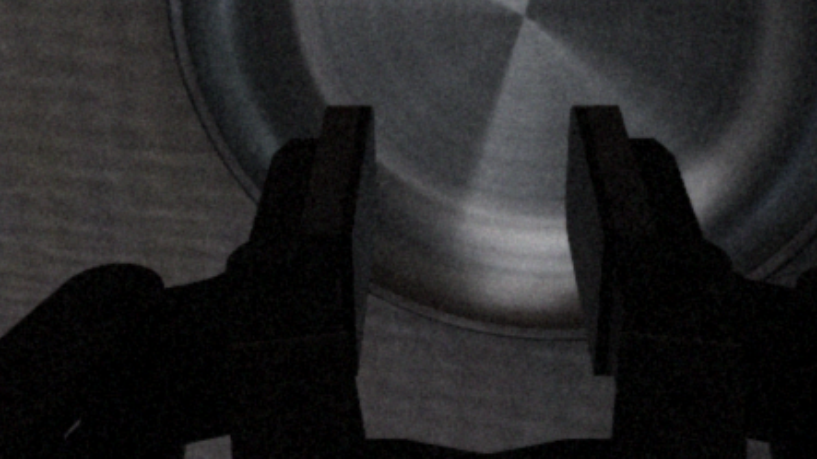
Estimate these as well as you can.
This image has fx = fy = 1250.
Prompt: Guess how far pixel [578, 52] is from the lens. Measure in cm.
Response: 24.9 centimetres.

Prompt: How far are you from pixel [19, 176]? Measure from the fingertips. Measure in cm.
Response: 15.7 centimetres.

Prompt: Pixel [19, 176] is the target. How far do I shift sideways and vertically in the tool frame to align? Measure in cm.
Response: Left: 10.6 centimetres and down: 5.9 centimetres.

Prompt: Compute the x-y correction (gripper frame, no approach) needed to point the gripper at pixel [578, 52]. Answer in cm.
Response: Right: 2.2 centimetres and down: 1.1 centimetres.

